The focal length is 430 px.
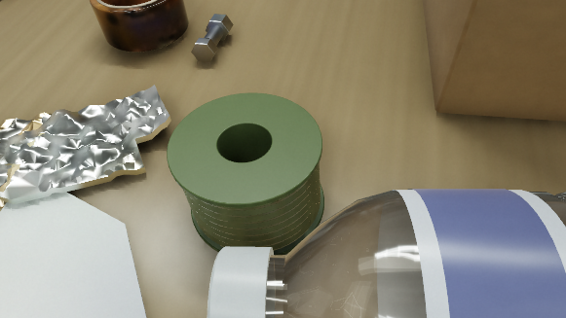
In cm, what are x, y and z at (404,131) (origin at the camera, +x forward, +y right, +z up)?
(18.5, 5.3, 1.2)

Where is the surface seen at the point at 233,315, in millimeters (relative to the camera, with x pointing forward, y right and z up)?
(94, -11, -34)

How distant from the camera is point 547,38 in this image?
0.156 meters

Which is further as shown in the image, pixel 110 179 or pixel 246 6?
pixel 246 6

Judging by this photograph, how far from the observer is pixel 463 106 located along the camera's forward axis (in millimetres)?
186

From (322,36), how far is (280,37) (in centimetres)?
2.4

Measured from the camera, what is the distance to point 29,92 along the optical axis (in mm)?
216

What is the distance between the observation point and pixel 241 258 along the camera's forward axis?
0.102 metres

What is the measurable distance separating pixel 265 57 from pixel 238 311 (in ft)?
0.518

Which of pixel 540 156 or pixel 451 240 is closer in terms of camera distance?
pixel 451 240

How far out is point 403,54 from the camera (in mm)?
222

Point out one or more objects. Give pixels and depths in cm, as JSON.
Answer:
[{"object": "crumpled silver wrapper", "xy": [85, 137], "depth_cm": 18.3}, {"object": "bolt", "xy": [218, 21], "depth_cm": 22.9}]

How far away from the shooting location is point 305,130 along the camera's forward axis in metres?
0.141

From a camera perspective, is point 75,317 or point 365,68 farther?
point 365,68

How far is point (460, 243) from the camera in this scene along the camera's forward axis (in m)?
0.084

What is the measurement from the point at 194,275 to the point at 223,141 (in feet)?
0.154

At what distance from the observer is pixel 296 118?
145mm

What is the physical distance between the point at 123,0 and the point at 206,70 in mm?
76
